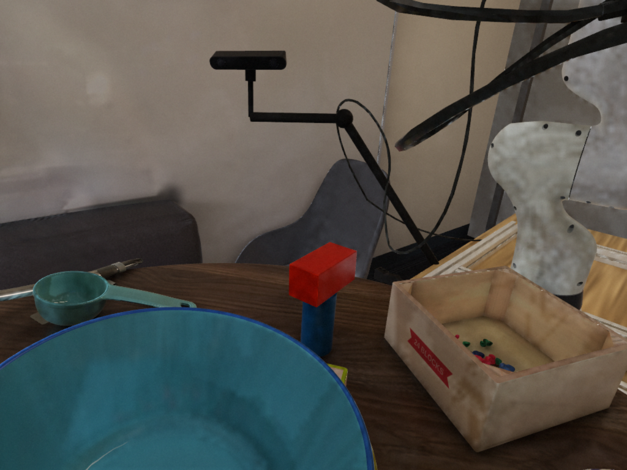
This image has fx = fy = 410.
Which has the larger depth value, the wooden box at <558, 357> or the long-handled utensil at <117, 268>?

The long-handled utensil.

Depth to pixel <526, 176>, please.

600 millimetres.

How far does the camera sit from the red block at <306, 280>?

323 millimetres.

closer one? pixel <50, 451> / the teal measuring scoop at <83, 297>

Pixel <50, 451>.

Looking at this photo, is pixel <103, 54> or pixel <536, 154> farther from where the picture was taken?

Pixel <103, 54>.

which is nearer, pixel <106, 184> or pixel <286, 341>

Pixel <286, 341>.

